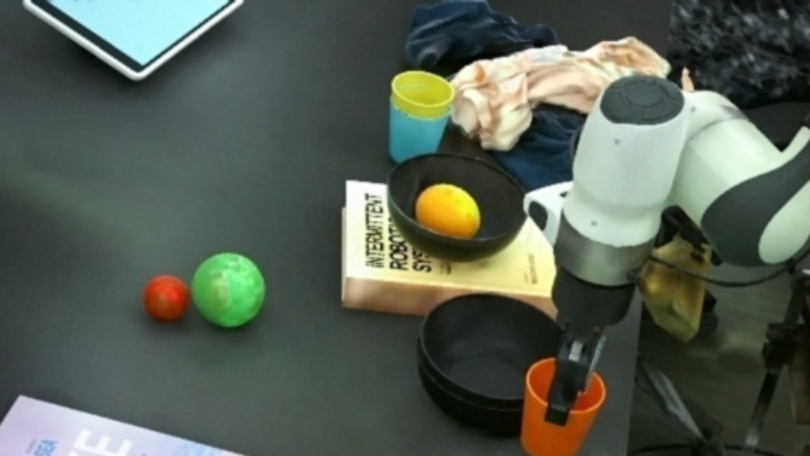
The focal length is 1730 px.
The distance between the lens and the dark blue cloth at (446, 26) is 2.43 m.
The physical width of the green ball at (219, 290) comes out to 0.08 m.
